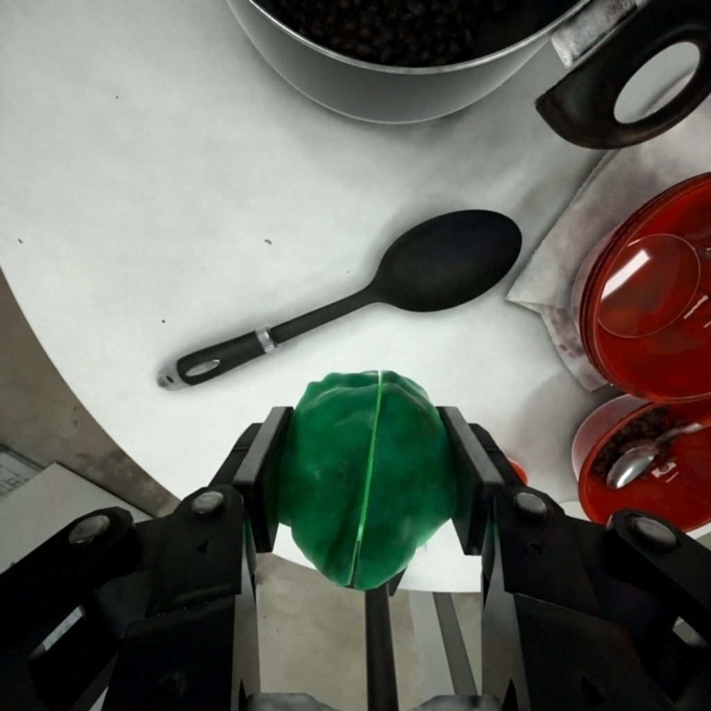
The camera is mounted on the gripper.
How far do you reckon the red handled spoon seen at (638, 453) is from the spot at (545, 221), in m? 0.259 metres
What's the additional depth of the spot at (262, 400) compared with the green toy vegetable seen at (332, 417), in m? 0.239 metres
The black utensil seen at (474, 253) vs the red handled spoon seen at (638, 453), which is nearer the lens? The black utensil
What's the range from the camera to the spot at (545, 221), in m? 0.268 metres
